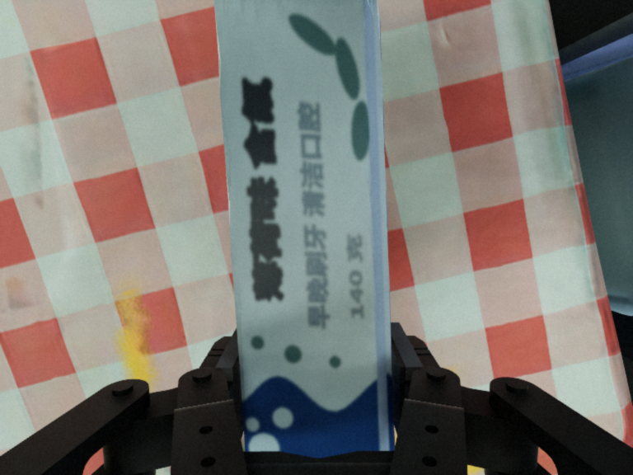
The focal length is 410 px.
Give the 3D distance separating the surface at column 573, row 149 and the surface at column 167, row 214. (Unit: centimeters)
roughly 26.2cm
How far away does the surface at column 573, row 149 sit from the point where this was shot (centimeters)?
roughly 26.0cm
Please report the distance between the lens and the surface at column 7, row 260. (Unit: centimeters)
roughly 25.9cm
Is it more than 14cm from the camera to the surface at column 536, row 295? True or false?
true
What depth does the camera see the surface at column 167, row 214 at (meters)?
roughly 0.258m
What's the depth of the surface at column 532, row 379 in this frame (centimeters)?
roughly 27.9cm
